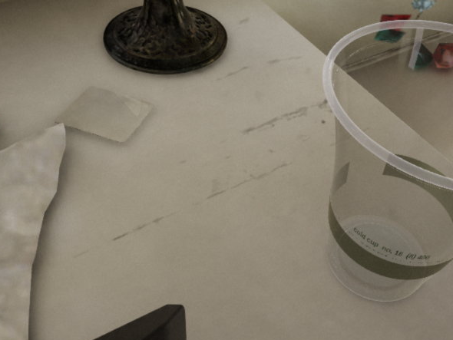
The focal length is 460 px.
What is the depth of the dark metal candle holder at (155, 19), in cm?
34.2
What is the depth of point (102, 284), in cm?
21.8
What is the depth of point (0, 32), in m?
0.34
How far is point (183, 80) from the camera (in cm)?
32.5
